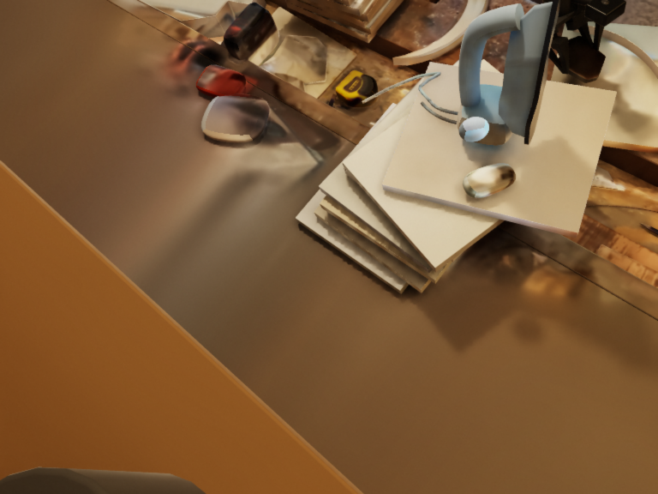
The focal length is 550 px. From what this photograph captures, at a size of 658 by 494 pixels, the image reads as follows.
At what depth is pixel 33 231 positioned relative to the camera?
1.594 feet

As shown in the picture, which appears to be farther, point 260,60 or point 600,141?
point 260,60

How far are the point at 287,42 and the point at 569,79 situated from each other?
61.9 cm

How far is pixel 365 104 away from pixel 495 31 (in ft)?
1.77

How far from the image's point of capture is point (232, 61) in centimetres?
126.2

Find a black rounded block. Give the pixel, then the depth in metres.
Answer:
(260, 40), 1.260 metres

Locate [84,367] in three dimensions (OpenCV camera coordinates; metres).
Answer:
(-0.186, 0.092, 0.421)

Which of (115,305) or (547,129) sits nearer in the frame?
(115,305)

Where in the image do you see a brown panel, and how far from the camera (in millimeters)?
(384, 13), 1172 millimeters

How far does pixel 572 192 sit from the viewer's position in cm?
80.1

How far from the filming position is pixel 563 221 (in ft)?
2.58

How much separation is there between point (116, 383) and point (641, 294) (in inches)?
31.12

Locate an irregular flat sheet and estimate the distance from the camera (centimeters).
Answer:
[298,58], 125.4 centimeters

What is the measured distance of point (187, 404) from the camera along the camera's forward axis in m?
0.39

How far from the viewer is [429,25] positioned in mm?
1173

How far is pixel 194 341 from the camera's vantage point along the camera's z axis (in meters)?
0.41

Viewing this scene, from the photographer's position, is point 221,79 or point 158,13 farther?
point 158,13

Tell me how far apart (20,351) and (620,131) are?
3.136 ft

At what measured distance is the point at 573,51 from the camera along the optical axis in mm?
969

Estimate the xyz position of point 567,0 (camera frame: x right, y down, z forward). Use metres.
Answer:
(0.383, -0.395, 0.887)

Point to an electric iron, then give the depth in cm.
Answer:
(518, 108), 72.3 cm
